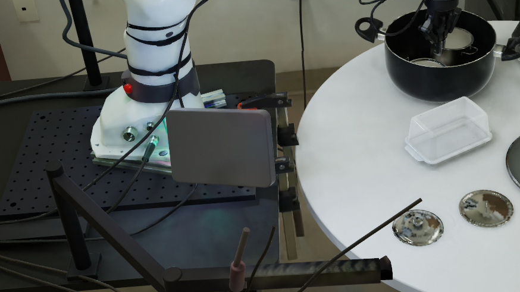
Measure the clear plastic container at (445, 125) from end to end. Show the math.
Actual span ≈ 16.0 cm
Opposite edges: (411, 143), (486, 113)
Span in the image = √((486 − 411)² + (143 − 113)²) = 81 px
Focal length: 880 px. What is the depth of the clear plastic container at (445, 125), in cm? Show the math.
Depth = focal length × actual span / span in the image = 880 × 16.0 / 81 = 173.8 cm
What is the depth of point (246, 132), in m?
1.055
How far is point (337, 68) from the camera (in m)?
3.161
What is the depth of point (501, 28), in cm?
211.2
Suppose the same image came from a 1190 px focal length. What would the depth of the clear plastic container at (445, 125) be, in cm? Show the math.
Depth = focal length × actual span / span in the image = 1190 × 16.0 / 81 = 235.1 cm
